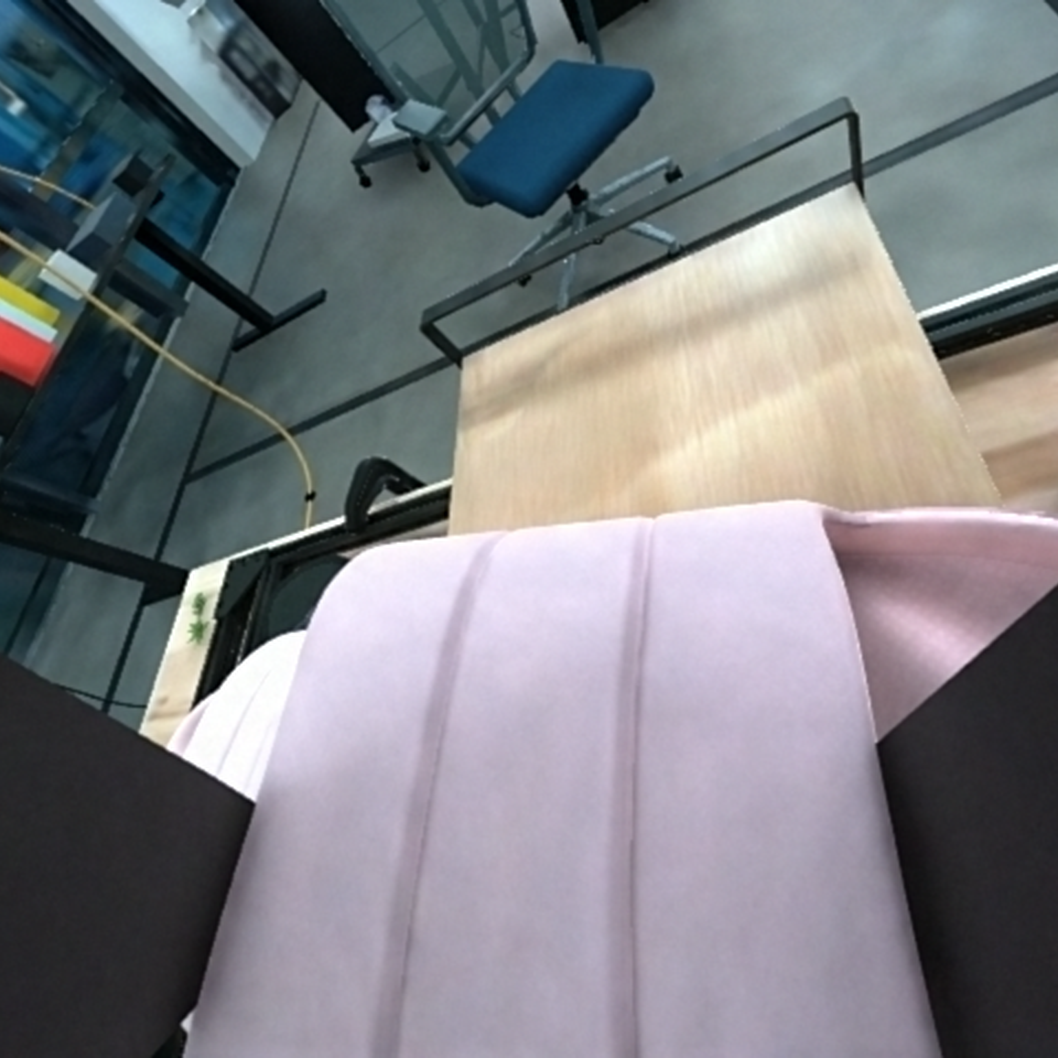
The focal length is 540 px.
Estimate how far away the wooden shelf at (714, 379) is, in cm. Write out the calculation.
True span ≈ 19.5 cm
Edges: (452, 478), (912, 306)
Span in the image = √((912 − 452)² + (478 − 306)²) = 491 px
Depth = focal length × true span ÷ span in the image = 540 × 19.5 ÷ 491 = 21.4 cm
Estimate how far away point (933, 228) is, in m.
1.32
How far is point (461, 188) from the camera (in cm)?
151.9
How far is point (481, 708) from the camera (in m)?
0.07
